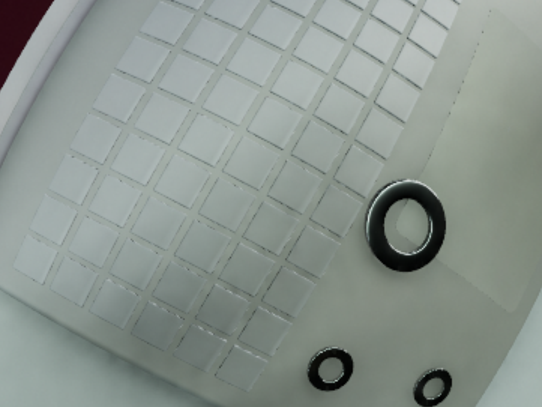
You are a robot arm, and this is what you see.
<question>Which one is closer to the lens, the small metal washer at (337, 350) or the spot at (21, 36), in this image?</question>
<answer>the spot at (21, 36)</answer>
<question>Report the depth value at the large steel washer at (412, 260).</question>
<answer>0.158 m</answer>
<question>How far is the large steel washer at (412, 260) away from the spot at (412, 221)?</question>
<answer>0.015 m</answer>
<question>Work out how far the spot at (383, 304) is from the camera's viewpoint.</question>
<answer>0.159 m</answer>
<question>In three-dimensional space, how far apart are the small metal washer at (337, 350) and the spot at (383, 304)?</question>
<answer>0.027 m</answer>
<question>Say the depth of the spot at (50, 380).</question>
<answer>0.155 m</answer>
